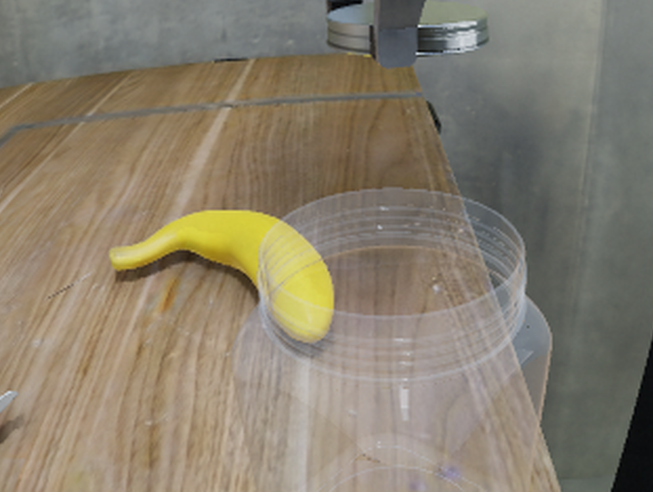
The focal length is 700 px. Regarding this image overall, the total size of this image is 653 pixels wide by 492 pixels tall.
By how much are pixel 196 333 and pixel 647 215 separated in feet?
2.943

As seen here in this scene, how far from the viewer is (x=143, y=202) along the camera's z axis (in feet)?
1.813

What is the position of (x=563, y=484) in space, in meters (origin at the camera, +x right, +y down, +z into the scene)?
(0.488, 0.493, 1.324)

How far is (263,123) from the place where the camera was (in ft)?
2.315

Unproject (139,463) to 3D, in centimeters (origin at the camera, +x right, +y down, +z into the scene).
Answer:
(-8.7, 9.8, 30.1)

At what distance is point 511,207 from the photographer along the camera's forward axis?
41.77 inches

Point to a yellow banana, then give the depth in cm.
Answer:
[221,228], 43.4 cm

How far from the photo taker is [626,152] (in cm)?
100.6

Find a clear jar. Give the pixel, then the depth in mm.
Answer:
[408,417], 172 mm

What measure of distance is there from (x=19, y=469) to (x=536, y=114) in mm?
880

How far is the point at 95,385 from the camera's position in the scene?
0.353m

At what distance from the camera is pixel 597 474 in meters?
1.326

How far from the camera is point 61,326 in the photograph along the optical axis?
0.404m

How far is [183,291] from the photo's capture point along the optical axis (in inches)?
16.92
